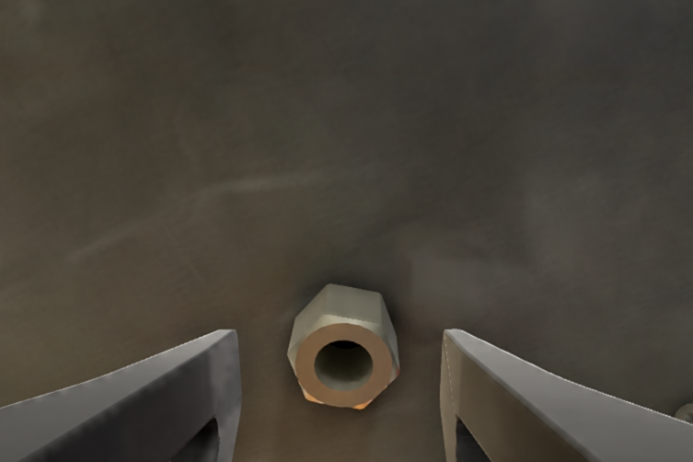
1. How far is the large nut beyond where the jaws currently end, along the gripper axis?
approx. 0.7cm
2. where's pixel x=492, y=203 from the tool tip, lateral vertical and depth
right: 2.7cm, up: 2.2cm, forward: 1.7cm
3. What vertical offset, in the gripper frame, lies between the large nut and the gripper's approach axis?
down: 0.7cm
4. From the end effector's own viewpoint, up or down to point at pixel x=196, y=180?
up
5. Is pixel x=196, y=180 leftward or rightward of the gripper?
left
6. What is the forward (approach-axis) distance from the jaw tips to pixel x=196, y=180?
approx. 1.7cm
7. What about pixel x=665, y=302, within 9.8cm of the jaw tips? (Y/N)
Y
